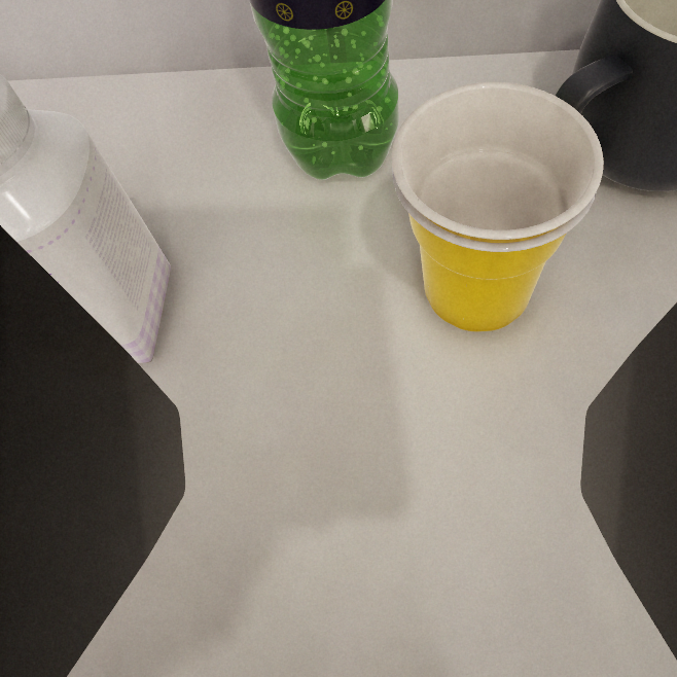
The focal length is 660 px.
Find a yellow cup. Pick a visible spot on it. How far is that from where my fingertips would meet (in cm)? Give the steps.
Where the fingertips would meet: at (382, 446), depth ≈ 8.3 cm
Yellow cup: at (498, 200), depth ≈ 29.4 cm
Forward = object depth - fingertip depth = 29.4 - 8.3 = 21.1 cm
Right of the fingertips ≈ 4.8 cm
Down from the fingertips ≈ -6.3 cm
Distance = sqrt(forward^2 + right^2 + down^2) = sqrt(21.1^2 + 4.8^2 + (-6.3)^2) = 22.5 cm
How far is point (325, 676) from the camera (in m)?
0.23
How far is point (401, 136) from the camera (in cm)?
24.1
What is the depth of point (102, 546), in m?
0.06
